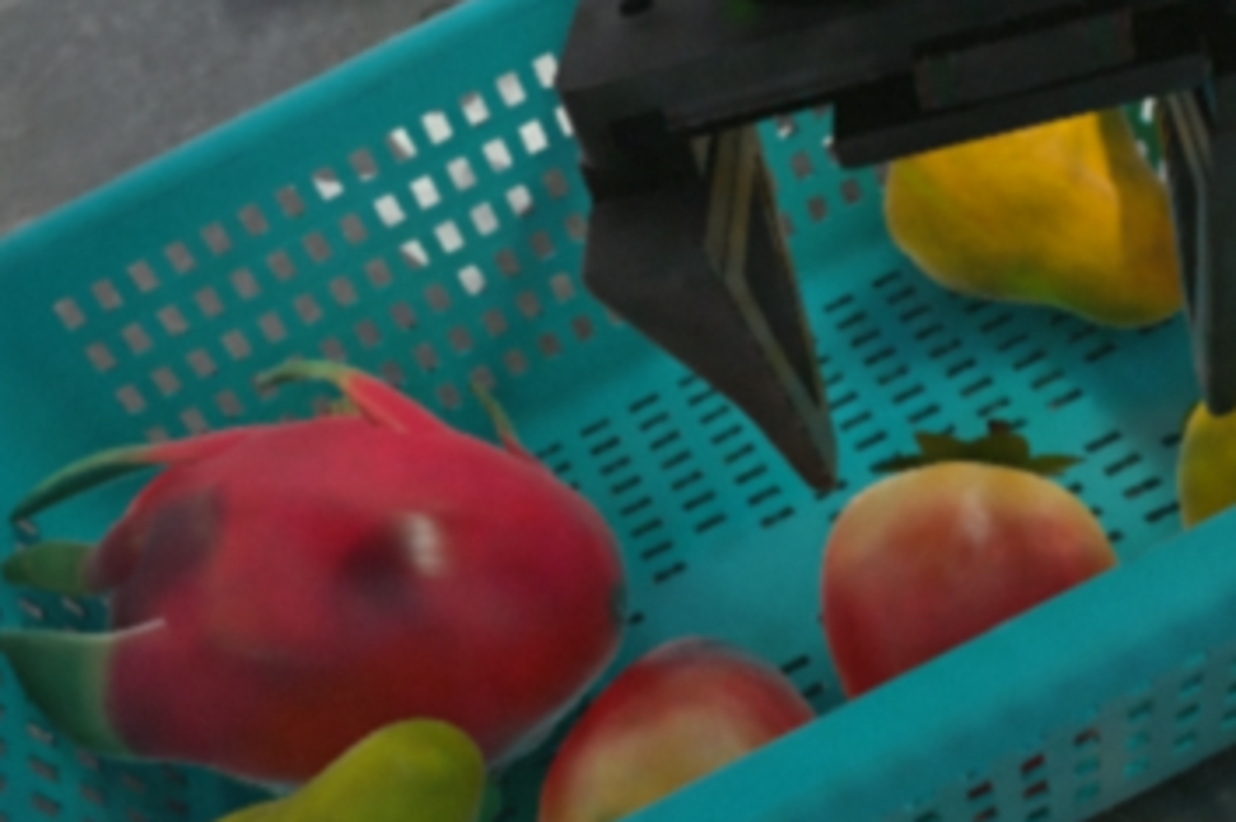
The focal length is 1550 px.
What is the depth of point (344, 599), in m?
0.312
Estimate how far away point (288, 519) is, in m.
0.317
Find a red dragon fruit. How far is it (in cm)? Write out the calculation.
Position in the image: (320, 533)
Endpoints: (268, 793), (350, 367)
Apparent size = √((350 - 268)² + (793 - 367)²) = 434 px
Real size ≈ 9.6 cm
Depth = focal length · real size / apparent size = 1550 · 9.6 / 434 = 34.3 cm
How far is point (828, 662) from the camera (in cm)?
36.0
